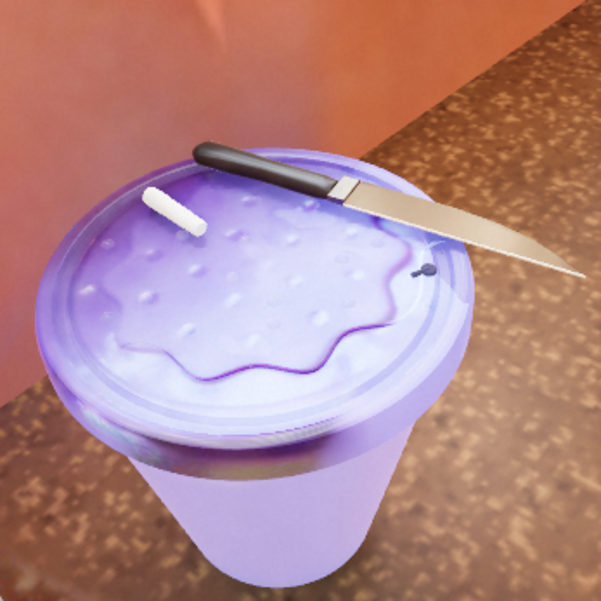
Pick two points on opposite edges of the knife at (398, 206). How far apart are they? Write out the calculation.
True span ≈ 21.3 cm
Edges: (194, 147), (555, 253)
Span in the image = √((555 − 194)² + (253 − 147)²) = 376 px
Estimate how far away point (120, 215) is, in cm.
54.0
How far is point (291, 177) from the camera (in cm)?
52.4
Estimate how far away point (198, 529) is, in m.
0.542
